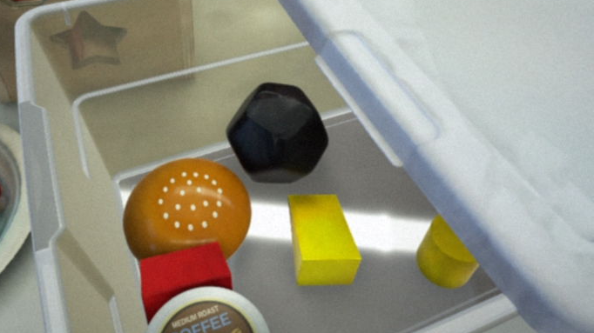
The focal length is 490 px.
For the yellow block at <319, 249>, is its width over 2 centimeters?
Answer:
Yes
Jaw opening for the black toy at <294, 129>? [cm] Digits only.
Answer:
5.4
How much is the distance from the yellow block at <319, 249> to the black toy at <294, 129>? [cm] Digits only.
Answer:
6.7
